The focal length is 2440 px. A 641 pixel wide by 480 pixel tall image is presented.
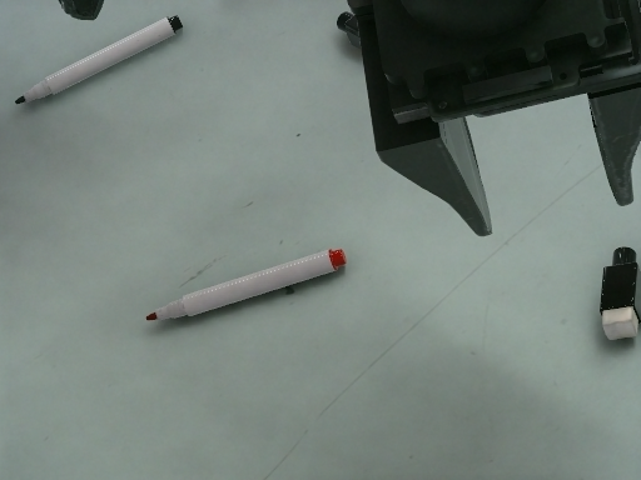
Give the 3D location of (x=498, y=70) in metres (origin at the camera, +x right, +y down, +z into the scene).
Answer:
(0.058, -0.055, 0.791)

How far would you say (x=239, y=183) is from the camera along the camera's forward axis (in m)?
1.079

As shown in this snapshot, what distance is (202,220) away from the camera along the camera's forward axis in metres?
1.070

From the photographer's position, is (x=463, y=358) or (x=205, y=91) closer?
(x=463, y=358)

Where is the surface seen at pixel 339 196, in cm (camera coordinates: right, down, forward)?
(0.8, -1.9, 104.7)

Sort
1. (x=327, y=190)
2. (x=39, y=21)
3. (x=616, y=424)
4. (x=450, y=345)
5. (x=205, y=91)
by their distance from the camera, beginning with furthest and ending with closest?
(x=39, y=21) > (x=205, y=91) > (x=327, y=190) > (x=450, y=345) > (x=616, y=424)

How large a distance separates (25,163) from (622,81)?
434 millimetres

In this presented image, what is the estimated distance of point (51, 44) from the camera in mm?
1212

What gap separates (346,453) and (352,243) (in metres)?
0.118

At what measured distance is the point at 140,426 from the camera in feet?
3.246

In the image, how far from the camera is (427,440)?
926 mm

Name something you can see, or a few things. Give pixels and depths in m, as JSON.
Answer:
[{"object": "black pen cap", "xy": [620, 313], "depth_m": 0.919}, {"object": "white pen", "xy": [82, 69], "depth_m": 1.174}]

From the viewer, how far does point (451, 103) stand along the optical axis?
79.1 centimetres

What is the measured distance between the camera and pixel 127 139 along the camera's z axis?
1132 mm

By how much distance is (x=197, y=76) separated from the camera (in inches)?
45.17

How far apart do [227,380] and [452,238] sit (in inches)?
4.31

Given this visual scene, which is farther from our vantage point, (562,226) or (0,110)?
(0,110)

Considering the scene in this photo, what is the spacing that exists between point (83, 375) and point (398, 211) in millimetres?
149
